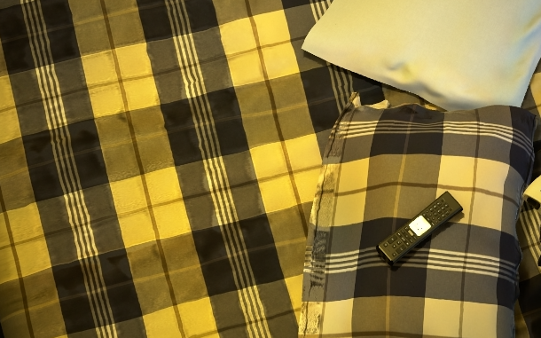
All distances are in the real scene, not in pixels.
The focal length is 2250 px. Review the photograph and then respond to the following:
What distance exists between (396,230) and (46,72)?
2.874 feet

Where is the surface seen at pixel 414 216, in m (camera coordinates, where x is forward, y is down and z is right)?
(4.522, 0.095, 0.290)

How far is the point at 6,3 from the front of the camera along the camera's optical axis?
16.102 feet

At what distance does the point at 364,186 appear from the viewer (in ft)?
15.099

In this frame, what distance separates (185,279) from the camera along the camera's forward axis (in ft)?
15.229

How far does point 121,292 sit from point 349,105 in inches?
24.61

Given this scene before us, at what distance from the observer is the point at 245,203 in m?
4.716

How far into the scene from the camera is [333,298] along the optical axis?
453.9 cm

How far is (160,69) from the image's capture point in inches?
191.05

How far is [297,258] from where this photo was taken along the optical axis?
466.5 centimetres

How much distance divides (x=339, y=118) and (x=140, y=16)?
1.654ft

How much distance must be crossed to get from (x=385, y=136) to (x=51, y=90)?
741 mm

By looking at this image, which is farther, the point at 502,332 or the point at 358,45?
the point at 358,45

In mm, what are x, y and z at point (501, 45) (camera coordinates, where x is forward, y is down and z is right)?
(4786, -263, 492)

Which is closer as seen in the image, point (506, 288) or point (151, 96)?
point (506, 288)

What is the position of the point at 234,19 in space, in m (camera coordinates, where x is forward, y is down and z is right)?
(4.879, -0.326, -0.078)

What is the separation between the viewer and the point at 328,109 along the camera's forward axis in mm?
4813

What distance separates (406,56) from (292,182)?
0.363 meters

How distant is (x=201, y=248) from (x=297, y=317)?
254 millimetres

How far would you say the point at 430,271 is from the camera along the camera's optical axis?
14.715 feet
